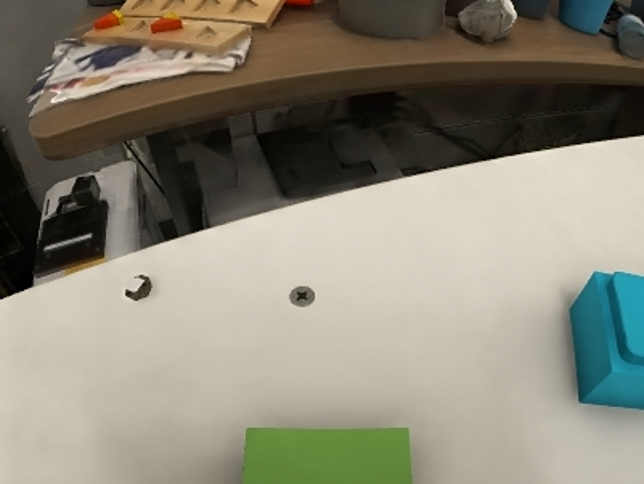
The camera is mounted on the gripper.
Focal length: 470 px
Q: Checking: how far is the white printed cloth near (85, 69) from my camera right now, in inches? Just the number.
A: 16.6
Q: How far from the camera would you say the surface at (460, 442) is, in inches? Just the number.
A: 4.1
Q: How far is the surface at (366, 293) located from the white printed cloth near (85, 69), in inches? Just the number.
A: 17.0
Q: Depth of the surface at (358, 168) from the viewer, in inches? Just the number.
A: 36.6
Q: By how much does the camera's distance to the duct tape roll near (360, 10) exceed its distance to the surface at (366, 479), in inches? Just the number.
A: 14.1
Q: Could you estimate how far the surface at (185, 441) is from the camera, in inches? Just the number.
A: 4.1
